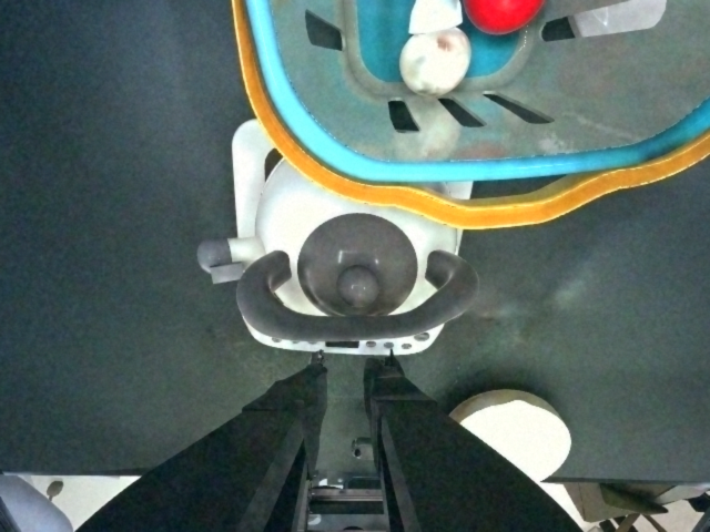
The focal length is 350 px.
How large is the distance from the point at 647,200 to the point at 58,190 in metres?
0.444

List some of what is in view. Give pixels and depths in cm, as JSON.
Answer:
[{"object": "kitchen utensil", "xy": [443, 55], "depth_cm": 19.4}, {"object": "white kettle", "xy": [274, 246], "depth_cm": 18.2}]

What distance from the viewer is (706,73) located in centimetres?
13.1

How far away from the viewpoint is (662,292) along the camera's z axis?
305mm

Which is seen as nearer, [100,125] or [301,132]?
[301,132]

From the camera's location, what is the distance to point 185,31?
0.223 m

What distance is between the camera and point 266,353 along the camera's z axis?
0.327 metres

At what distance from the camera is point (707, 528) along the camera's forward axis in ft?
1.433

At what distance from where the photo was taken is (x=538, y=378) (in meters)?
0.343

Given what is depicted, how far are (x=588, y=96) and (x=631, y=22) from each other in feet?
0.313

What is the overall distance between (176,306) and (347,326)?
23.3 cm

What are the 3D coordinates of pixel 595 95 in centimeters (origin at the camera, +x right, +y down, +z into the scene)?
(11.4, -8.1, 16.9)

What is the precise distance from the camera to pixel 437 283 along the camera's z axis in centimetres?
17.4

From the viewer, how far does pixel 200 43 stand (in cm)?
22.6

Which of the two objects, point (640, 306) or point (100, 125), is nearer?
point (100, 125)

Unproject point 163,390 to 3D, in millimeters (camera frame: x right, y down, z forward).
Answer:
(-186, 121, 344)

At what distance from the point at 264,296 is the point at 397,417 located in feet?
0.280

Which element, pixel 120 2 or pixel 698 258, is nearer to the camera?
pixel 120 2
